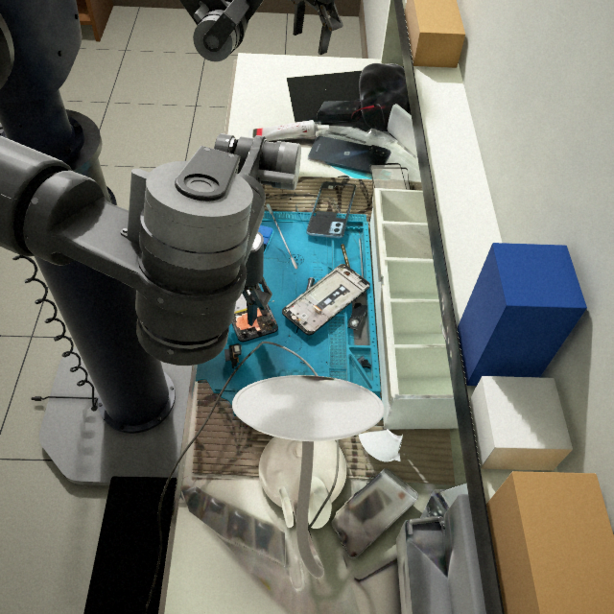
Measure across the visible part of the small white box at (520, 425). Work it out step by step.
Physical size ≈ 10.6 cm
Edge pixels: (520, 377), (520, 469)
Apparent size = 469 − 377 = 92 px
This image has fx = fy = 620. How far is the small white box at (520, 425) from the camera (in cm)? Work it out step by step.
Depth = focal length × physical size ÷ apparent size = 620 × 10.6 ÷ 92 = 71.4 cm
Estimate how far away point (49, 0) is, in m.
0.814
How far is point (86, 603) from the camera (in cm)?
106.5
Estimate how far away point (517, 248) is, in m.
0.699
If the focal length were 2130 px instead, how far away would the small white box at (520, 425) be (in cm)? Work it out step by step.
Depth = focal length × physical size ÷ apparent size = 2130 × 10.6 ÷ 92 = 245.4 cm
